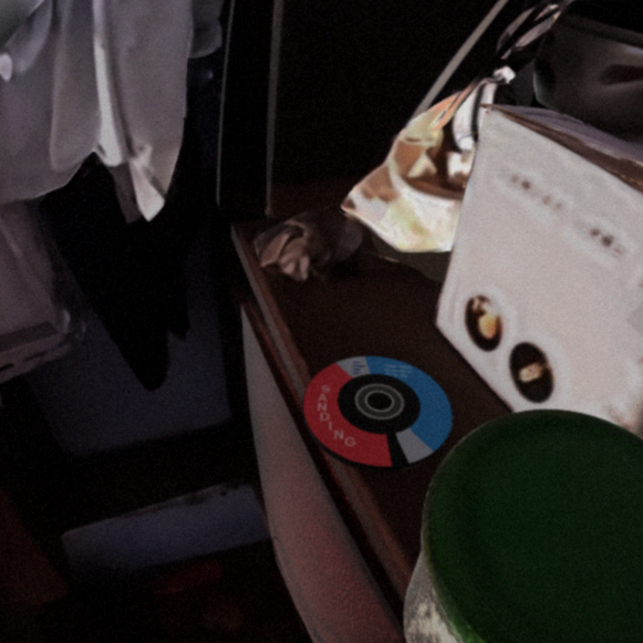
depth margin the spot at pixel x=84, y=273 over the white clothes near x=78, y=100 ... 7.7 in.
distance from camera to the spot at pixel x=561, y=376 ... 9.8 in.
distance from camera to the spot at pixel x=123, y=143 ... 14.8 in.
sensor-to-spot at pixel x=329, y=410 distance ... 11.1 in.
larger camera distance the spot at pixel x=566, y=54 or the spot at pixel x=89, y=214 ... The spot at pixel x=89, y=214.
the spot at pixel x=442, y=200 observed depth ... 13.9 in.
the white clothes near x=78, y=100 → the spot at pixel x=84, y=273 length ... 9.8 in.
